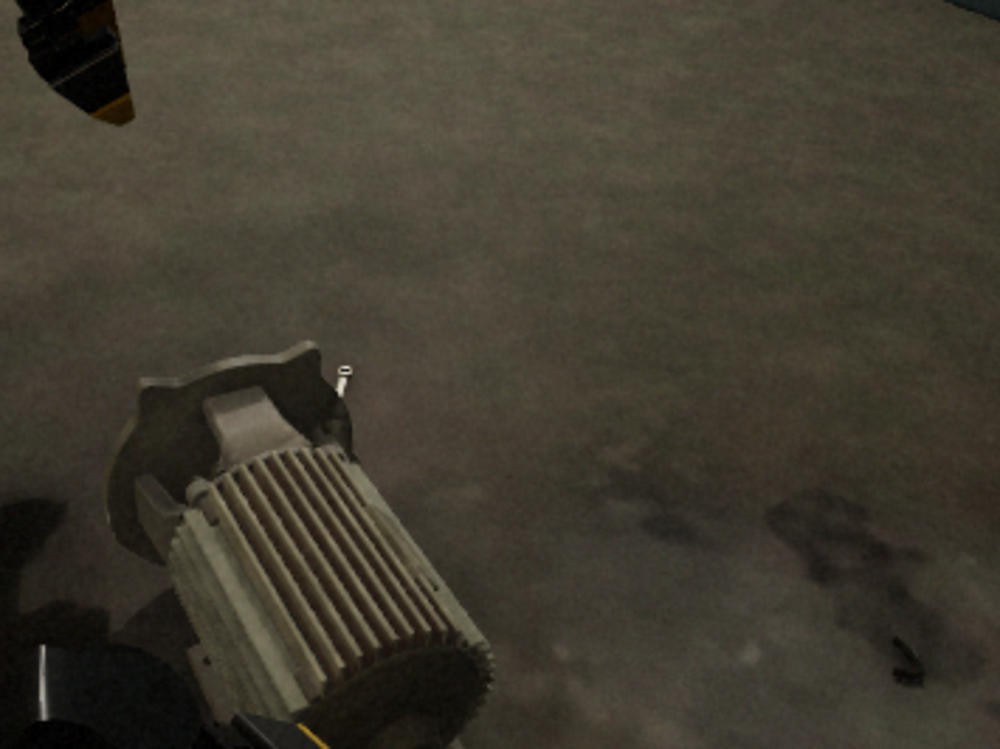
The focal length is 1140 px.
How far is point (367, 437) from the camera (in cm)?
108.7
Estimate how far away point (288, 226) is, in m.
1.388
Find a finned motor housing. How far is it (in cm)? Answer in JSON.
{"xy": [207, 446], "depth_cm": 85.2}
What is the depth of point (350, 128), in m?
1.615
